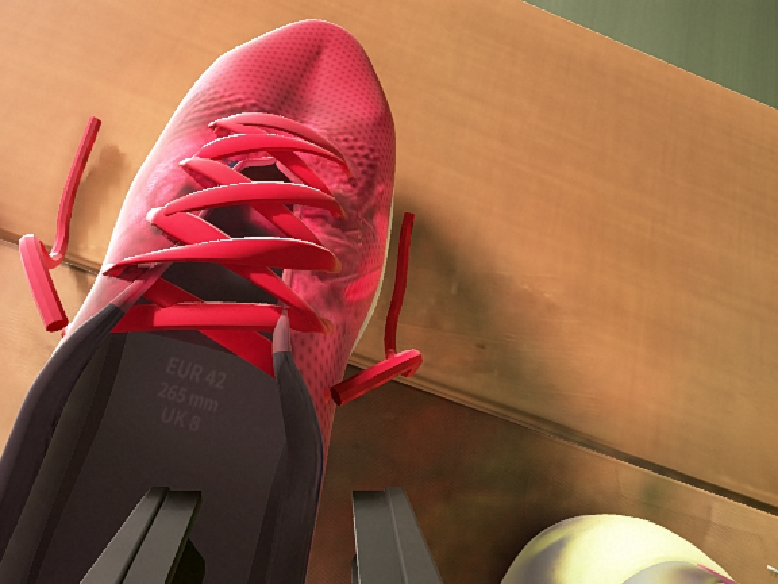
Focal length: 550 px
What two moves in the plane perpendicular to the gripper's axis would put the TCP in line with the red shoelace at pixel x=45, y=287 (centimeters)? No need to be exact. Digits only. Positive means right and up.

-5, +6

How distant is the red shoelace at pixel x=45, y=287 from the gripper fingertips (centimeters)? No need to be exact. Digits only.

8

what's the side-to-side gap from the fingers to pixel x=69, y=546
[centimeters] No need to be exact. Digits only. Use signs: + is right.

-7

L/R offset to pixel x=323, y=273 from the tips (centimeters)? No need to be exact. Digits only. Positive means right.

+1

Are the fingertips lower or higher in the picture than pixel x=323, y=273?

lower

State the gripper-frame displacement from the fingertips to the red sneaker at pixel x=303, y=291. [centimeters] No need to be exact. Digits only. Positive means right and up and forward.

+1, +6, +1

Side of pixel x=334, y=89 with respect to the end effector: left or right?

right

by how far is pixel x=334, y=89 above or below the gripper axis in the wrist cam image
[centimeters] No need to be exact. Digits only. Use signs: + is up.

+12

